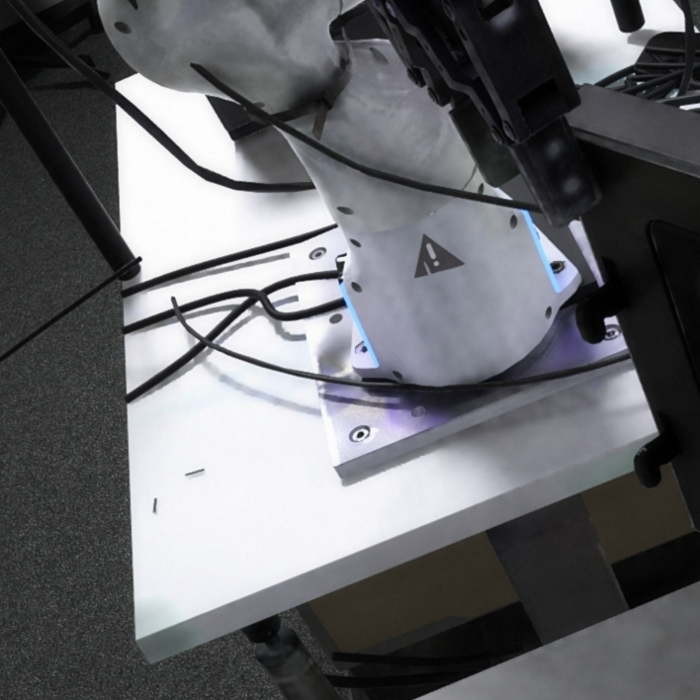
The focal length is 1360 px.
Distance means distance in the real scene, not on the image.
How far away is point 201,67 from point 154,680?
4.447 ft

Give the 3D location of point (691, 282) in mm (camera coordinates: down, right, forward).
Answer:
(-25, 125, 496)

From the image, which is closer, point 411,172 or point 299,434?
point 411,172

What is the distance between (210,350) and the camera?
3.916 feet

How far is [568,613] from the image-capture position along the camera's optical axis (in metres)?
1.061

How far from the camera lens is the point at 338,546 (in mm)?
960

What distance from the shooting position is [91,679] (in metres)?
2.038

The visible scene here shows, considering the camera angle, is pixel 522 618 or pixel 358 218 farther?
pixel 522 618

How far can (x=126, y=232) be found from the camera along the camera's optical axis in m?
1.402

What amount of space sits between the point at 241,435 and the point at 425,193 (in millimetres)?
287

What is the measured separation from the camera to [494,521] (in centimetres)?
95.0

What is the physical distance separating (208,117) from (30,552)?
1.066m

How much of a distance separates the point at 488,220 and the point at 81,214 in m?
0.479

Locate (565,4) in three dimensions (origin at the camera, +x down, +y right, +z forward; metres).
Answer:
(-0.356, 0.221, 1.404)

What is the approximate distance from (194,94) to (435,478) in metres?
0.756

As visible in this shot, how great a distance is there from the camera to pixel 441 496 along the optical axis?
3.141ft

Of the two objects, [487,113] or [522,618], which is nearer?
[487,113]

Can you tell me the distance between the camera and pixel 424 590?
1212 mm

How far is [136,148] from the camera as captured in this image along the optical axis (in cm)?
153.1

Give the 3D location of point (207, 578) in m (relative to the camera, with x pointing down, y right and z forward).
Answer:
(0.166, -0.103, 0.987)

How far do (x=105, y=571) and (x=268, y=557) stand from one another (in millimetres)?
1285

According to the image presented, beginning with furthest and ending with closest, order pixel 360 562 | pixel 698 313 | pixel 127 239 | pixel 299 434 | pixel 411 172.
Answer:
pixel 127 239, pixel 299 434, pixel 360 562, pixel 411 172, pixel 698 313

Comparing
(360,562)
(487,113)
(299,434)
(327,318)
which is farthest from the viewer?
(327,318)
